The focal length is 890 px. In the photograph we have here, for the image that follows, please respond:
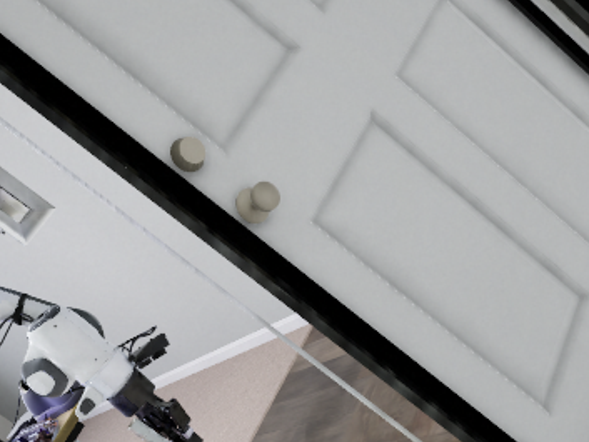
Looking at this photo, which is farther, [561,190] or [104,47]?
[561,190]

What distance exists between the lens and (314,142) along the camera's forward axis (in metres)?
1.623

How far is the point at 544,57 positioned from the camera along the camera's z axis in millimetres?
2024

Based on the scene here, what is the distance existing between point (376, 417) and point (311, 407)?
533 mm

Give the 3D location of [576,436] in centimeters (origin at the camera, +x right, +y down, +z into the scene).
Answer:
(53.7, 41.0, 171.1)

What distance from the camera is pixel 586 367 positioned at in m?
1.781

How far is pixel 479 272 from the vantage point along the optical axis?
1720mm

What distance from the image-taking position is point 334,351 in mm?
3514

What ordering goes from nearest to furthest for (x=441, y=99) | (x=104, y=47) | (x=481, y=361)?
(x=104, y=47)
(x=481, y=361)
(x=441, y=99)

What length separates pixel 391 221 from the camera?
5.422ft

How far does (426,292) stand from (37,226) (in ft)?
2.320

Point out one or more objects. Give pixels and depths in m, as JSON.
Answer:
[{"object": "wire shelf rack", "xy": [152, 437], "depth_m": 1.380}]

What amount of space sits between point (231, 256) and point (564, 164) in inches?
33.19

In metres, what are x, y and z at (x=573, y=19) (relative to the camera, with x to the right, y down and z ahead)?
(0.676, -0.490, 2.180)

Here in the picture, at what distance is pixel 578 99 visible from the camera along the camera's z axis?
2.035m

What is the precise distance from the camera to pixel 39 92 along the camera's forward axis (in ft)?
4.511

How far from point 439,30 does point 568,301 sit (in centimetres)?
61.8

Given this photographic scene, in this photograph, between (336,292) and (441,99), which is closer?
(336,292)
